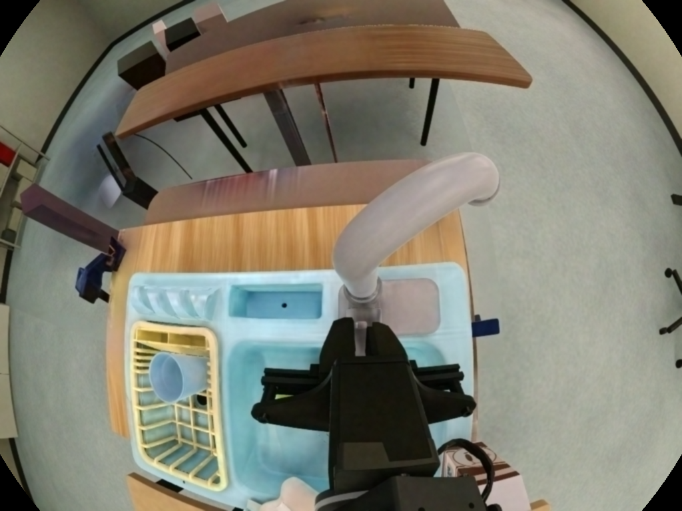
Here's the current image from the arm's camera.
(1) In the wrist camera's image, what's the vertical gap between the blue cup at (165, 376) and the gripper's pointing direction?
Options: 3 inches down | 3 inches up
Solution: 3 inches down
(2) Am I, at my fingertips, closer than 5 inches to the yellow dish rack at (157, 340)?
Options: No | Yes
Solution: No
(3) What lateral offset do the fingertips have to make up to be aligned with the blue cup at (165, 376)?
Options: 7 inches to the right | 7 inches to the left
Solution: 7 inches to the left
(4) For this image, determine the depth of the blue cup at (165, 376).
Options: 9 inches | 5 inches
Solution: 9 inches
